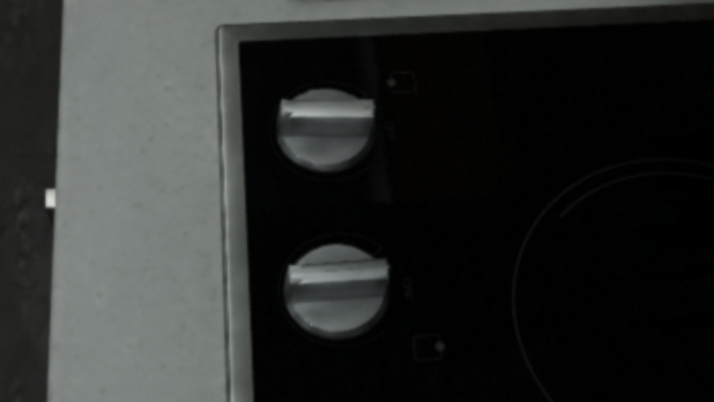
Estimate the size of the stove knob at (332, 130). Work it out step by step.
Actual span ≈ 4.1 cm
Edges: (276, 130), (375, 130)
Span in pixels = 375 − 276 = 99 px
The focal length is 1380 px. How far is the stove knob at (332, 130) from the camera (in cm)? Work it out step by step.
Depth = focal length × actual span / span in pixels = 1380 × 4.1 / 99 = 57.2 cm
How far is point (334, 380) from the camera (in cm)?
52.8
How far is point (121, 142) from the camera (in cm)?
58.5
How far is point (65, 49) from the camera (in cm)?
60.8
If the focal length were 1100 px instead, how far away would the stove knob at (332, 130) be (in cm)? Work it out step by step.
Depth = focal length × actual span / span in pixels = 1100 × 4.1 / 99 = 45.6 cm
